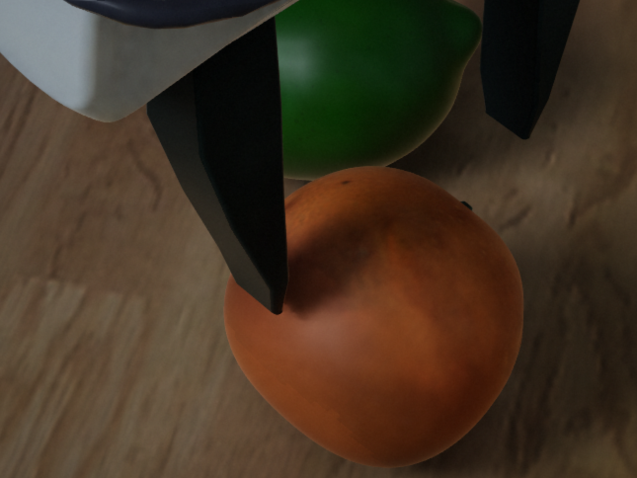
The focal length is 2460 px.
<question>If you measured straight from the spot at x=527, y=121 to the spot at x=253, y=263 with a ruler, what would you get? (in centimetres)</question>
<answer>9.7</answer>
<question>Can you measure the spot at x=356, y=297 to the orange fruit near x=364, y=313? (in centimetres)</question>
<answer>0.5</answer>
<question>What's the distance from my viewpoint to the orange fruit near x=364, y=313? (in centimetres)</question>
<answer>60.4</answer>
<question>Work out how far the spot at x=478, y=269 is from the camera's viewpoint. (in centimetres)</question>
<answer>61.4</answer>
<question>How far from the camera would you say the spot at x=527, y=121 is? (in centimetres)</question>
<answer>63.4</answer>
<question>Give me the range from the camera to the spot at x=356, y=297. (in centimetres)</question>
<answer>60.5</answer>
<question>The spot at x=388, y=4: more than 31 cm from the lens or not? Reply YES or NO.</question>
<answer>YES</answer>
